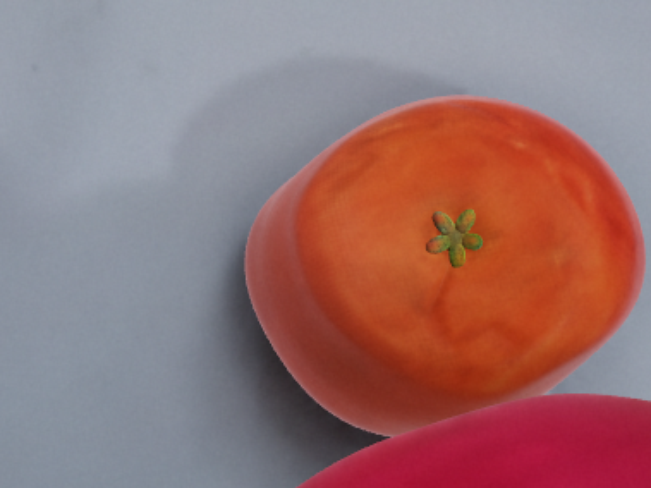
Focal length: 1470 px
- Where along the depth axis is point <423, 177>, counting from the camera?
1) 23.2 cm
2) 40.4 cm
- 1
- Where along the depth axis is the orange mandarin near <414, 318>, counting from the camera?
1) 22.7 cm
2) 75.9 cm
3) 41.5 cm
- 1
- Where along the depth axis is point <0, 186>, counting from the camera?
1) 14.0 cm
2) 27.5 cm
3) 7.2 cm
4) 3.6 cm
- 2
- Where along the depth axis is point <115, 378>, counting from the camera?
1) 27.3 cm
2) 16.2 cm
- 1
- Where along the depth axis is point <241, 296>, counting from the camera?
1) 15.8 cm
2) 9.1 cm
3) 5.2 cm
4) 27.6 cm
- 4
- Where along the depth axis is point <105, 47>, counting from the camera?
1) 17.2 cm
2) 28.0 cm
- 2
